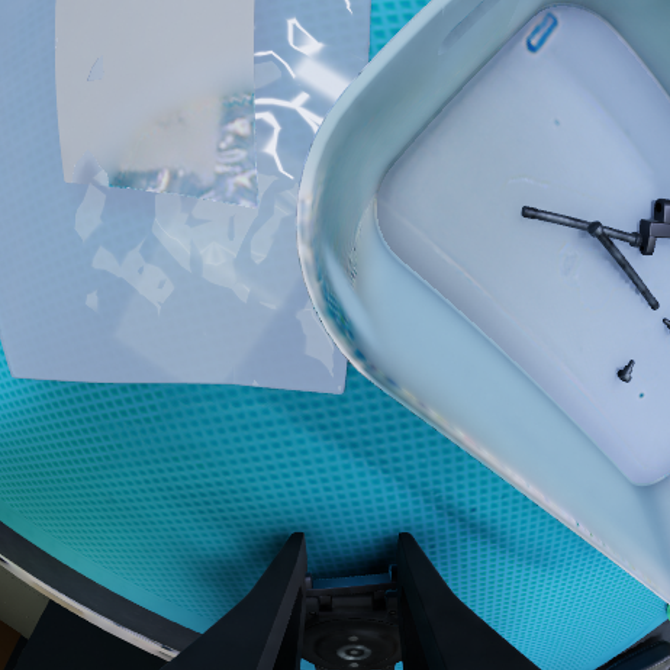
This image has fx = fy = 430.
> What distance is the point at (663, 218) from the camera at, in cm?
About 6.8 centimetres from the camera.
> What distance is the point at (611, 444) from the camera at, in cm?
About 9.1 centimetres from the camera.
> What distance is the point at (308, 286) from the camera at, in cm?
About 4.0 centimetres from the camera.
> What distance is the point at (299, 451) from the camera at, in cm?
About 9.8 centimetres from the camera.
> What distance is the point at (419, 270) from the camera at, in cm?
About 7.9 centimetres from the camera.
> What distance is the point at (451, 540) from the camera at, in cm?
About 10.7 centimetres from the camera.
